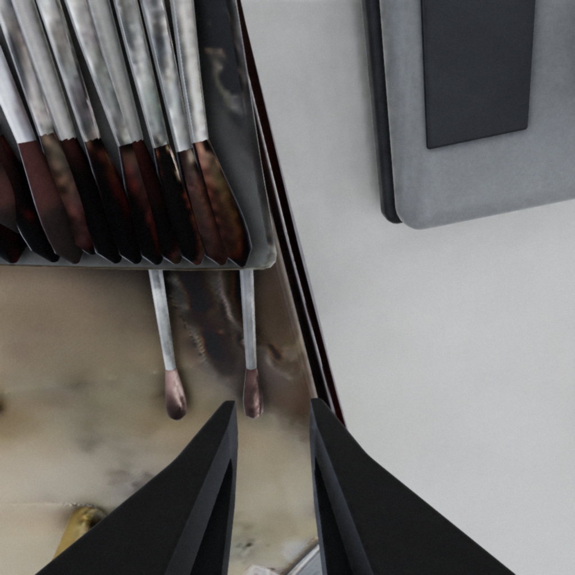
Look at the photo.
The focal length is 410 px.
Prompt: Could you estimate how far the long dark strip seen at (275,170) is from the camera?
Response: 0.136 meters.

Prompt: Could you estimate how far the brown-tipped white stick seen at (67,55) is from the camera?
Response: 0.066 meters.

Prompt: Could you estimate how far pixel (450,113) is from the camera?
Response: 0.590 meters.

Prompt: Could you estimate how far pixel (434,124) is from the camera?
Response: 0.595 meters.

